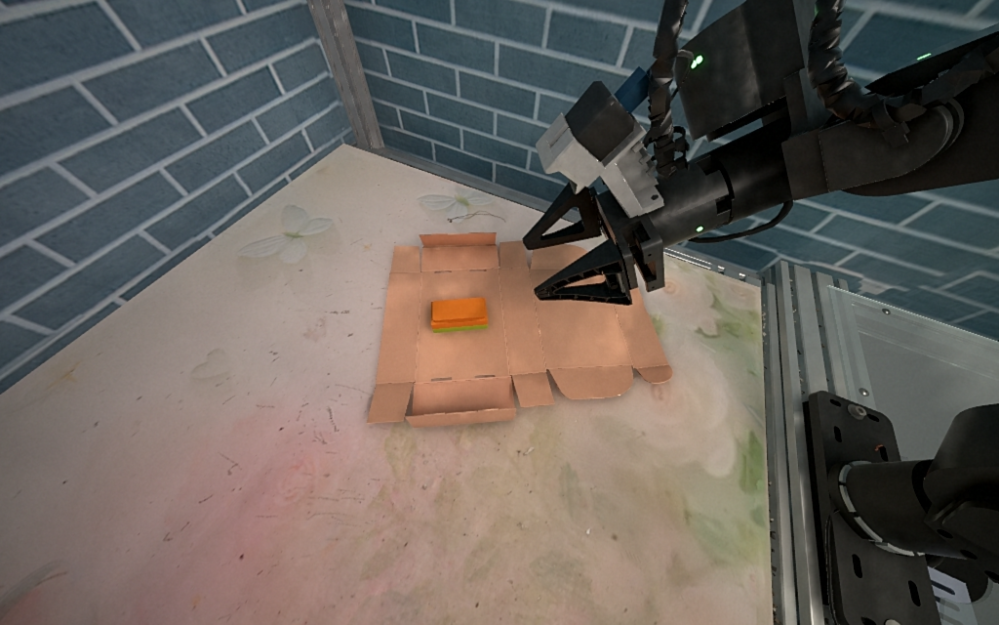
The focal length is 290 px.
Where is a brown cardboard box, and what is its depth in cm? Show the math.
Pixel: (411, 351)
Opposite edges: (382, 331), (652, 324)
Apparent span = sqrt((652 - 382)^2 + (331 - 324)^2) = 270 px
True span ≈ 31.9 cm
Distance from the camera = focal length * true span / apparent span = 290 * 31.9 / 270 = 34.3 cm
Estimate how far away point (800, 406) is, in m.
0.322
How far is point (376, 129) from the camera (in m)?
0.557
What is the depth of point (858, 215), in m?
0.358
